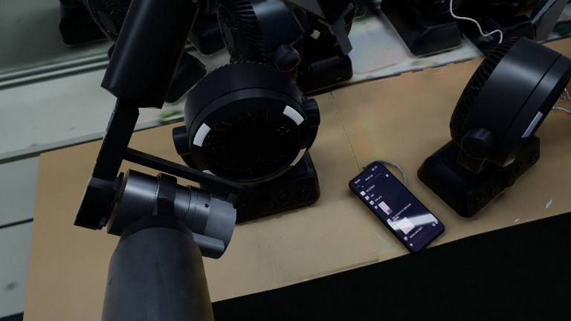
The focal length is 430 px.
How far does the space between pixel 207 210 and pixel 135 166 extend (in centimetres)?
49.7

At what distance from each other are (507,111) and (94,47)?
35.85 inches

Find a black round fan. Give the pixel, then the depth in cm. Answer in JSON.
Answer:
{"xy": [497, 160], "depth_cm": 62.5}

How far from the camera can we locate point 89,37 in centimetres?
103.3

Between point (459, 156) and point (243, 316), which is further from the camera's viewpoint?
point (243, 316)

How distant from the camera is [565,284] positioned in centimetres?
141.3

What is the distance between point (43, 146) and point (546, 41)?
3.626 feet

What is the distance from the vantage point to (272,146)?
0.63m

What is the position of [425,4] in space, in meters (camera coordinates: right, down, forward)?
(0.295, -0.328, 0.913)

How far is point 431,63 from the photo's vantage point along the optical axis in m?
0.95

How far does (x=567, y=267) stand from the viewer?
1.45 metres

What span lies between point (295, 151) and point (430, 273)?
3.331 feet

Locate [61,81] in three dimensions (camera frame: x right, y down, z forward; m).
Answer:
(-0.508, -0.179, 0.984)

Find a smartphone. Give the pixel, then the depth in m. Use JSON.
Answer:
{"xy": [404, 218], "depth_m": 0.725}

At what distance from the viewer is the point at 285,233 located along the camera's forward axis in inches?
29.14

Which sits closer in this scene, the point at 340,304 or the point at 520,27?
the point at 520,27

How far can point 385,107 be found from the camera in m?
0.89

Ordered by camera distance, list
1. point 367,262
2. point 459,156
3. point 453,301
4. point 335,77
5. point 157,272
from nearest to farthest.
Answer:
point 157,272
point 459,156
point 367,262
point 335,77
point 453,301

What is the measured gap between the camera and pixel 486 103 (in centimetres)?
58.3
